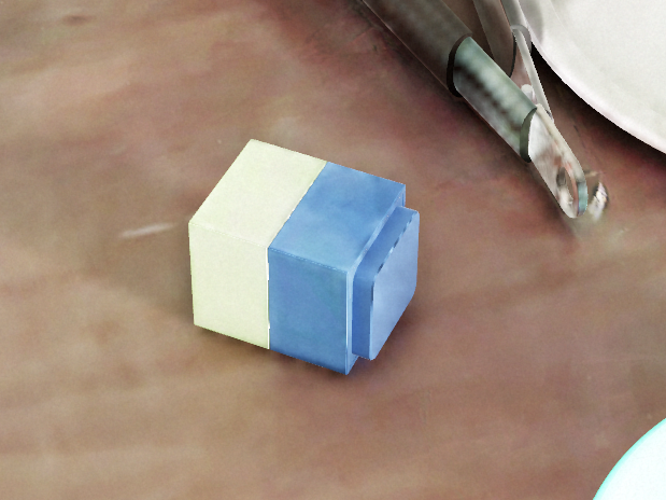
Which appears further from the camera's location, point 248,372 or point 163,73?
point 163,73

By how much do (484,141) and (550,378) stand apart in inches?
3.25

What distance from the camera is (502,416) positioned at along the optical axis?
471mm

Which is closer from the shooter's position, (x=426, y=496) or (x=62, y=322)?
(x=426, y=496)

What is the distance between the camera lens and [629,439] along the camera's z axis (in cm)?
46.6

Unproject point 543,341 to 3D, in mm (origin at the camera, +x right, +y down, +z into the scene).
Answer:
(48, 21, 488)

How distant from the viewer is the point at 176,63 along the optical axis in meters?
0.561

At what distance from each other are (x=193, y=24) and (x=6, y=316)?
0.117m

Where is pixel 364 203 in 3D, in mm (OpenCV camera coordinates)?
(7, -10, 473)

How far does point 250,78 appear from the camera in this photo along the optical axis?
0.557 meters

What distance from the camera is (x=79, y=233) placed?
51.3 centimetres

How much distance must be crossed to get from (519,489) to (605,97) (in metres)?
0.126

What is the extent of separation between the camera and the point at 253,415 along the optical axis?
1.543 feet

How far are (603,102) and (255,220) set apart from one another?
11.4cm

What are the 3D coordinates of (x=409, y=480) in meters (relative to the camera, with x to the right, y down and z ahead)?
(0.016, 0.049, 0.457)

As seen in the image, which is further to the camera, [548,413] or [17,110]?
[17,110]

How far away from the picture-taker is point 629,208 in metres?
0.521

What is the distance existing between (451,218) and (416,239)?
1.48 inches

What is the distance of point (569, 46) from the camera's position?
1.822 feet

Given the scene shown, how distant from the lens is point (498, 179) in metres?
0.528

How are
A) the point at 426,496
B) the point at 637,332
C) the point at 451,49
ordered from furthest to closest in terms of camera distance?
1. the point at 451,49
2. the point at 637,332
3. the point at 426,496

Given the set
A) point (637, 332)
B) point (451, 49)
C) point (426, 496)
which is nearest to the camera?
point (426, 496)
